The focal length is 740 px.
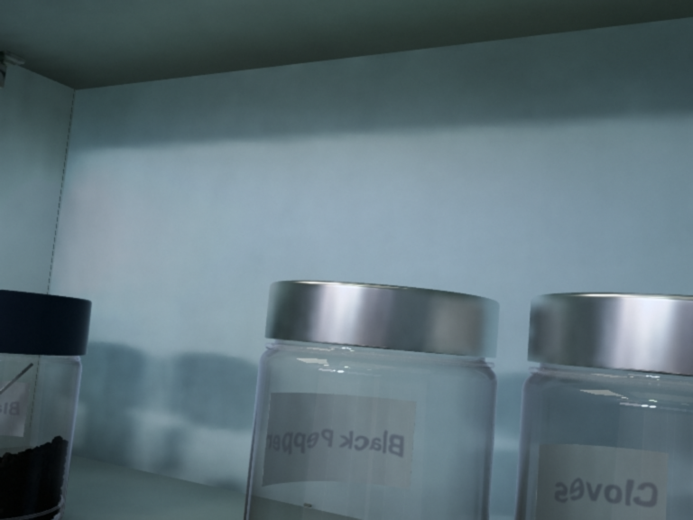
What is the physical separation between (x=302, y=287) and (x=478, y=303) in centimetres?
5.4

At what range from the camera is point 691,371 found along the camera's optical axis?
6.56 inches

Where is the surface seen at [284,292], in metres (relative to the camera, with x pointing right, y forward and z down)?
(-0.019, 0.230, 0.010)

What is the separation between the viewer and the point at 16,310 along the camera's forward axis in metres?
0.319

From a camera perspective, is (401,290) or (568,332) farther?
(401,290)

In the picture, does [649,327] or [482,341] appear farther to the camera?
[482,341]

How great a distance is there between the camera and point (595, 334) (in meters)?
0.180

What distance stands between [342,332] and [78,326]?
7.18 inches

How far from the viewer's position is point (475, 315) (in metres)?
0.223

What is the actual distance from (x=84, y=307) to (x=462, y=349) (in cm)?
20.8

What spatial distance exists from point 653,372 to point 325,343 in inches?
3.54

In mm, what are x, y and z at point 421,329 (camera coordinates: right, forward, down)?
(22, 214, 20)

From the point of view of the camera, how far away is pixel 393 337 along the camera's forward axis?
0.212 meters

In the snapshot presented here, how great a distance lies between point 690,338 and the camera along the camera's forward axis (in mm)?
168

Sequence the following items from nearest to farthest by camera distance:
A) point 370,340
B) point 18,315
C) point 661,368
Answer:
point 661,368, point 370,340, point 18,315

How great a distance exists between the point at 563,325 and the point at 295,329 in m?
0.079

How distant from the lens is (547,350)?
7.63 inches

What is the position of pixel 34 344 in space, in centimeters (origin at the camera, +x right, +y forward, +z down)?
(-13.7, 32.4, 3.7)

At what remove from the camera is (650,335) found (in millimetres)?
171

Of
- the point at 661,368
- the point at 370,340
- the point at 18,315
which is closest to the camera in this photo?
the point at 661,368

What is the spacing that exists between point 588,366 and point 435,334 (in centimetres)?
4.8

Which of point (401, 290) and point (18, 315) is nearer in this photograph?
point (401, 290)

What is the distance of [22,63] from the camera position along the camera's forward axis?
51.8 centimetres
